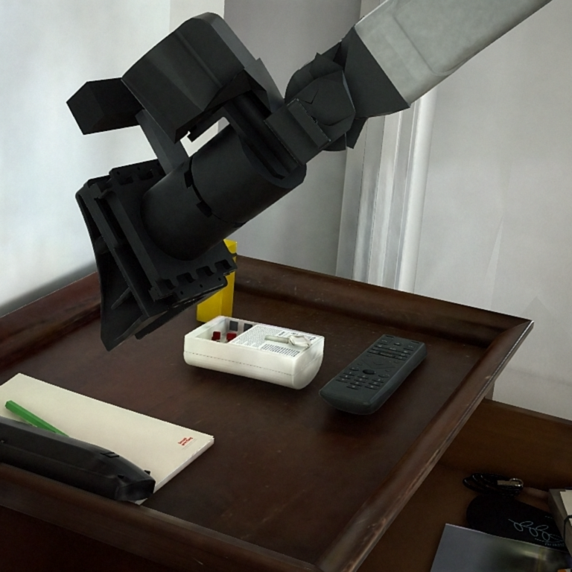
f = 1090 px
What is the distance between the camera and the white rectangular box at (x=297, y=367)?
[a] 37 inches
[b] 61 inches
a
What is the distance between the camera and the dark grey remote control at (x=398, y=354)?
[a] 18 inches
[b] 9 inches
[c] 84 inches
[d] 39 inches
d
What is the distance between the camera and the long black bar at (x=62, y=452)?
[a] 56 inches
[b] 29 inches
b
What is the distance between the camera and point (x=520, y=207)?
[a] 274 inches
[b] 152 inches
[c] 47 inches
[d] 84 inches
d
What is the distance between the camera and point (x=380, y=283)?
[a] 47 inches
[b] 86 inches
b
What is the distance between the camera and point (x=191, y=366)?
[a] 27 inches
[b] 39 inches
[c] 18 inches
b
